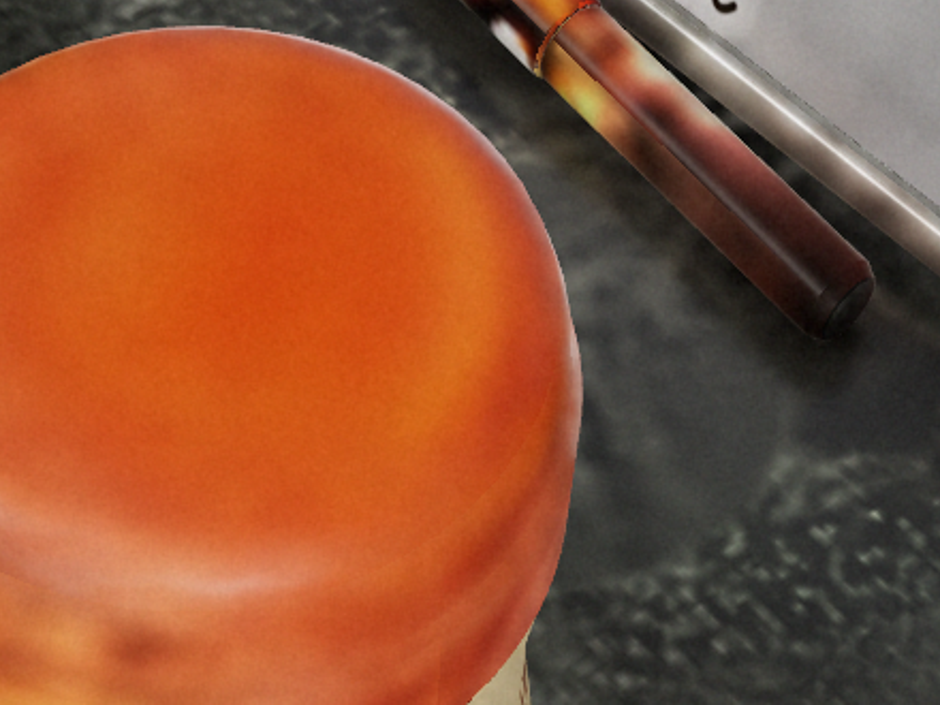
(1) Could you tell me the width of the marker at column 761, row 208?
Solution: About 0.6 in.
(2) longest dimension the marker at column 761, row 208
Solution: About 2.8 in.
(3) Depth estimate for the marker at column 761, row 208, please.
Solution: About 20.8 in.
